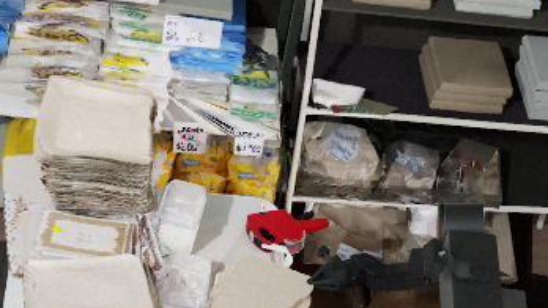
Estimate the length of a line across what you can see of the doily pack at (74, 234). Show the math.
Physical span ≈ 21.1 cm
Edge pixels: (39, 229), (124, 241)
Apparent span = sqrt((124 - 39)^2 + (241 - 229)^2) = 86 px
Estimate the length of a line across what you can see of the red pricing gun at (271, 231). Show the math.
Physical span ≈ 22.1 cm
Edge pixels: (245, 231), (320, 231)
Apparent span = 320 - 245 = 75 px
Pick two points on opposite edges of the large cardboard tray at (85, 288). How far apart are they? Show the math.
Physical span ≈ 28.9 cm
Edge pixels: (23, 306), (151, 298)
Apparent span = sqrt((151 - 23)^2 + (306 - 298)^2) = 128 px
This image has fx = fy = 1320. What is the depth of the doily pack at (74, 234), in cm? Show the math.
Distance = focal length * physical span / apparent span = 1320 * 21.1 / 86 = 323.9 cm
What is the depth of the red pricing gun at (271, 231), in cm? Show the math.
Distance = focal length * physical span / apparent span = 1320 * 22.1 / 75 = 389.0 cm
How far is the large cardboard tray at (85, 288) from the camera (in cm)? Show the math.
Distance = focal length * physical span / apparent span = 1320 * 28.9 / 128 = 298.0 cm
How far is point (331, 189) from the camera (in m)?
4.341
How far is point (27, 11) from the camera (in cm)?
391.4
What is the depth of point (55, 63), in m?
4.058
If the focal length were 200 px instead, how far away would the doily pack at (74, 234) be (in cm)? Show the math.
Distance = focal length * physical span / apparent span = 200 * 21.1 / 86 = 49.1 cm
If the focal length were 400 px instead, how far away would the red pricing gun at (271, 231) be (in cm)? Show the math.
Distance = focal length * physical span / apparent span = 400 * 22.1 / 75 = 117.9 cm
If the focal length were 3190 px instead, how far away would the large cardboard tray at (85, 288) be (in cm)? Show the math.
Distance = focal length * physical span / apparent span = 3190 * 28.9 / 128 = 720.2 cm
